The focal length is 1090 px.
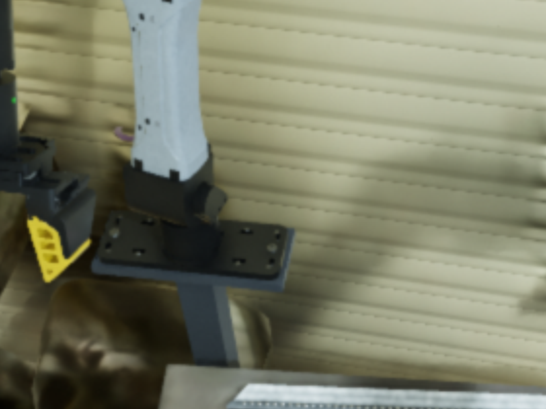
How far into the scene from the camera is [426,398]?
1043 millimetres

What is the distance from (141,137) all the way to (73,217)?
29.3cm

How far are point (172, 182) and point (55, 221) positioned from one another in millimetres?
311

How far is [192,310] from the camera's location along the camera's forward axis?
1.244 m

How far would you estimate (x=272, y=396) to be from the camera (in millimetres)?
1060

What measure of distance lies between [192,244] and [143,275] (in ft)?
0.251

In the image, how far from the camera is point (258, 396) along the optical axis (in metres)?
1.061

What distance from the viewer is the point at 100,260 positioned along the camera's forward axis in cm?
118.1

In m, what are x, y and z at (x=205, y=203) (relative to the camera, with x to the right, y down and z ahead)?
(-0.065, -0.001, 1.064)

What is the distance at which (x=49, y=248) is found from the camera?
2.503 ft

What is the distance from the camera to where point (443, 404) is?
40.94 inches

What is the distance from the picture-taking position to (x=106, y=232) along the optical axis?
1199mm

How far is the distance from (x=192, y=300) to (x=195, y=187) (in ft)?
0.672

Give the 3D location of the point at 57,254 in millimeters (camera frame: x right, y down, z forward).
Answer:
(-149, 35, 760)

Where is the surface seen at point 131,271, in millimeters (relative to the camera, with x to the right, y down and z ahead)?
(-152, 73, 1175)

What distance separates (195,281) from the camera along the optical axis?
1167 mm
